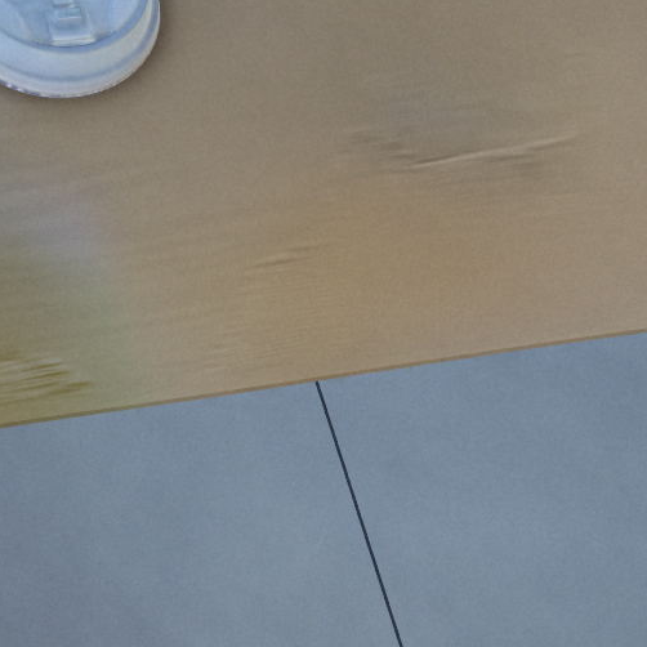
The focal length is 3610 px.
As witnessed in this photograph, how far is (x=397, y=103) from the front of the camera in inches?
52.23

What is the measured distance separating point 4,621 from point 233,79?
59.4 cm

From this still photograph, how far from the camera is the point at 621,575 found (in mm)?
1934

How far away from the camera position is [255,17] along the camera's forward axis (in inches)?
52.48

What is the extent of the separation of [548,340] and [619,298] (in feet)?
0.112

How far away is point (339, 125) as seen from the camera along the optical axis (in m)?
1.316

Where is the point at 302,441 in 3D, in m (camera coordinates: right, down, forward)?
(-0.011, 0.063, 1.935)

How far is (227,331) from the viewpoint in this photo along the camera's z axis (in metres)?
1.261

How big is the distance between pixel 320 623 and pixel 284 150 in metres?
0.616

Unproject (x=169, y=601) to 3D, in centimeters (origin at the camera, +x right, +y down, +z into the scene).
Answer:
(-8.0, 14.3, 186.9)

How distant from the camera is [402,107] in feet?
4.351

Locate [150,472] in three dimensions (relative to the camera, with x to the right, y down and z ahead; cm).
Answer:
(-9.1, 7.8, 190.5)

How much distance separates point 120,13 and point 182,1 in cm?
3.9

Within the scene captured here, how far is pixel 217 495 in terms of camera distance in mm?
1907

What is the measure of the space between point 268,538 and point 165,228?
641 millimetres

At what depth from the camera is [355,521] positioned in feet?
6.288

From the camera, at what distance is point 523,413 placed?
197.3 centimetres
